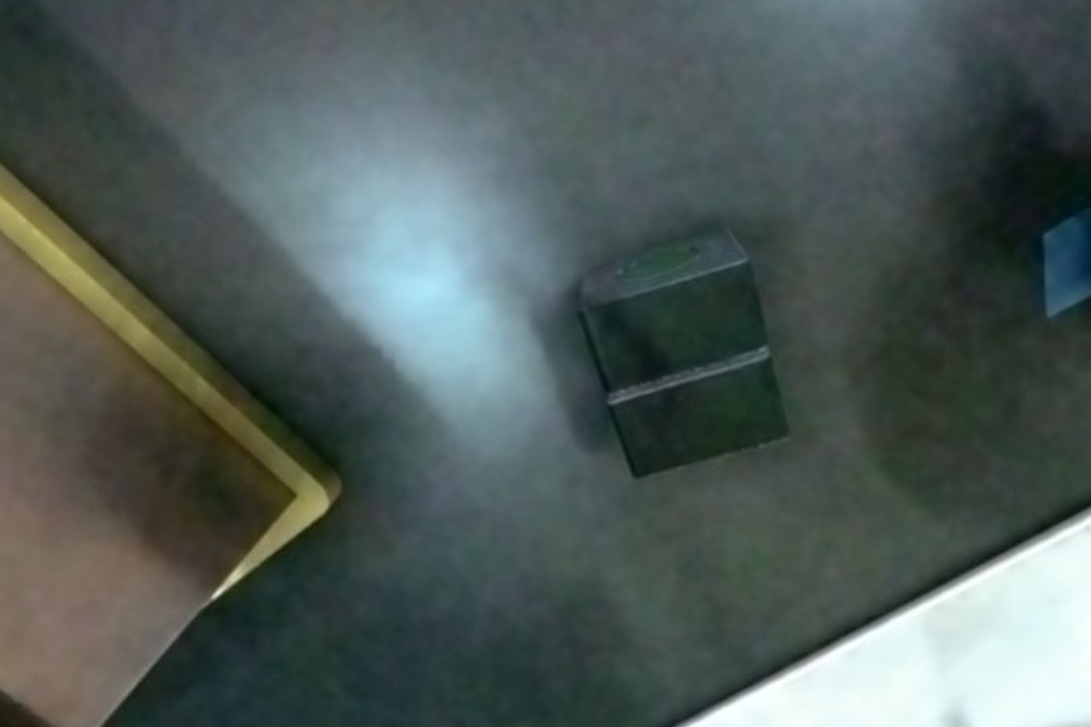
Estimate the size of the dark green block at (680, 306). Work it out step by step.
Real size ≈ 3.6 cm
Edges: (585, 336), (755, 284)
Size in pixels = √((755 − 585)² + (336 − 284)²) = 178 px
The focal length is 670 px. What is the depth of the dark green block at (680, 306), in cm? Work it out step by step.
Distance from the camera = focal length × real size / size in pixels = 670 × 3.6 / 178 = 13.6 cm
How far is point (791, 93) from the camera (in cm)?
15.7
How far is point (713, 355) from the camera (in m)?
0.142
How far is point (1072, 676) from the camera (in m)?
0.215
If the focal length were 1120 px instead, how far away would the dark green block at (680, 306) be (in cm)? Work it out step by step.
Distance from the camera = focal length × real size / size in pixels = 1120 × 3.6 / 178 = 22.7 cm
